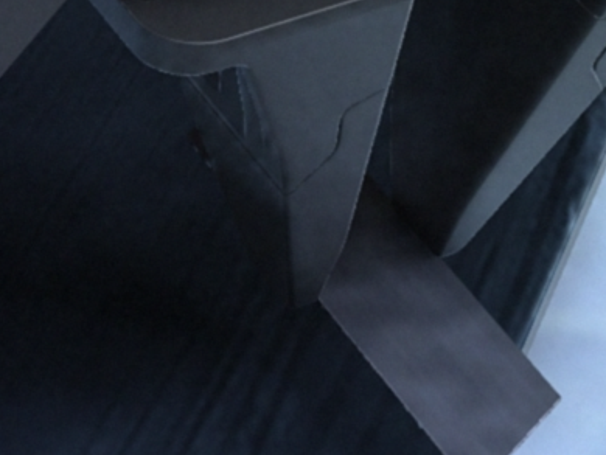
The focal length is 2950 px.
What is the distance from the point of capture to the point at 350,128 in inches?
12.73

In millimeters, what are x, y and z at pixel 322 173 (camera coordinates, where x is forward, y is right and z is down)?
(330, 2, -6)

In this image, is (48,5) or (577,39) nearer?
(48,5)

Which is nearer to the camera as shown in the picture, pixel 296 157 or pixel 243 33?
pixel 243 33

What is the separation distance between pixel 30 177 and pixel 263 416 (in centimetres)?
5.5

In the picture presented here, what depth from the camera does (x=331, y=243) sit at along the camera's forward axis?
35.0 centimetres

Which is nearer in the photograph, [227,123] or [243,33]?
[243,33]

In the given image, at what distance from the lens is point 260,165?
1.098 ft

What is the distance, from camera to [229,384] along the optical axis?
1.245 ft

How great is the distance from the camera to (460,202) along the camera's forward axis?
36.0 centimetres

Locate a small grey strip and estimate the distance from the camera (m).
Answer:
(449,365), 0.356 m

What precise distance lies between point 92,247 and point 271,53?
105 millimetres

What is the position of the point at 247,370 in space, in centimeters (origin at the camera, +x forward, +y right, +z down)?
(38.2, -0.7, 1.8)

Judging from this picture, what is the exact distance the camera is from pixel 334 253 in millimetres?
353

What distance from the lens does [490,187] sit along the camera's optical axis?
35.8cm

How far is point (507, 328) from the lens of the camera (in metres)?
0.391
